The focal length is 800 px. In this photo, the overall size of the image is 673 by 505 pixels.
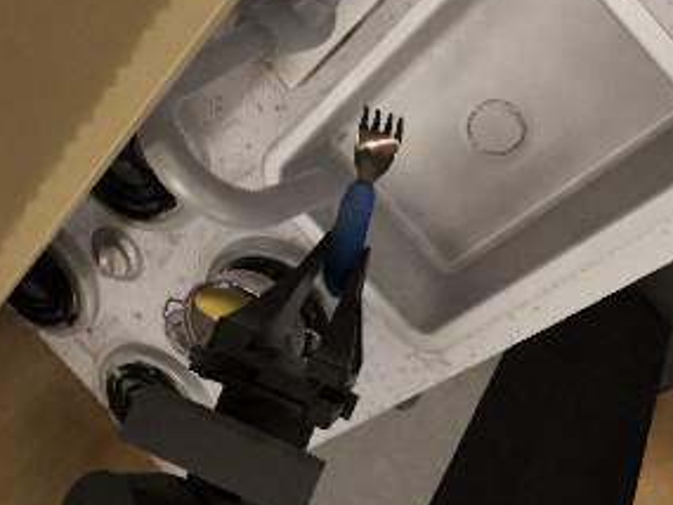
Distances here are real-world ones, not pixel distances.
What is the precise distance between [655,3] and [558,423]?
0.559 meters

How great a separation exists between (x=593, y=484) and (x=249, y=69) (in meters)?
0.591

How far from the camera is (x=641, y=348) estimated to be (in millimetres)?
1074

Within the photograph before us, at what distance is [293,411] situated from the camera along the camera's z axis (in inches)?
16.11

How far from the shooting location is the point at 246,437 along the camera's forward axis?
1.143ft

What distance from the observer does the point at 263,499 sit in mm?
345

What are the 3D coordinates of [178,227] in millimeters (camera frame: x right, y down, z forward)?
(-127, -20, 629)

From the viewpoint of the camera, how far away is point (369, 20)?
1.569 feet

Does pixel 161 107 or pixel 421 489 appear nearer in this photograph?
pixel 161 107

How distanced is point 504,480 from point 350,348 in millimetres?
457

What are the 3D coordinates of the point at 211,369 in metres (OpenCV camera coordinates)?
(-0.065, 0.061, 0.408)

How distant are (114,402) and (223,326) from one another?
1.328ft

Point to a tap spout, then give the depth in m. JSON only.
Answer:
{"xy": [197, 182], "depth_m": 0.338}

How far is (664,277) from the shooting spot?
1.137m

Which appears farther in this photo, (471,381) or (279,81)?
(471,381)

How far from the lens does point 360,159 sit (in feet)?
1.554

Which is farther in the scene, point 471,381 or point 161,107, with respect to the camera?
point 471,381

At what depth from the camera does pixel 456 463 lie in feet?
3.035
